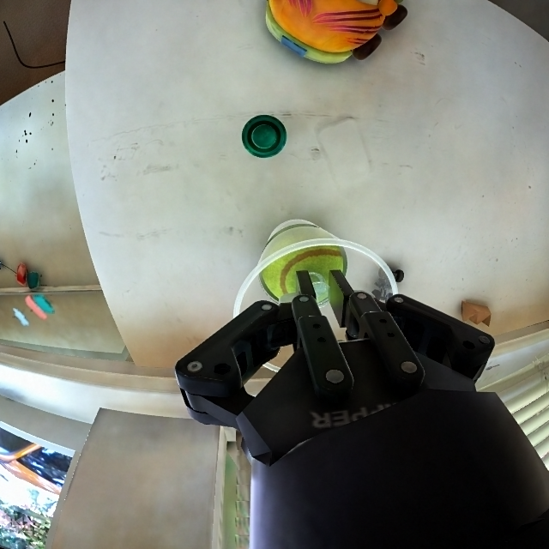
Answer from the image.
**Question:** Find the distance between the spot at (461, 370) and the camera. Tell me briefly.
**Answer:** I'd estimate 0.086m.

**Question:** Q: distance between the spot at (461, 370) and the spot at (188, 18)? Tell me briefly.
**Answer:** ~0.291m

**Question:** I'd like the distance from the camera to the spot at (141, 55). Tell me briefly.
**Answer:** Somewhere near 0.153m.

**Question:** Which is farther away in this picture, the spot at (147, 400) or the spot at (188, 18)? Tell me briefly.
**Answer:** the spot at (147, 400)

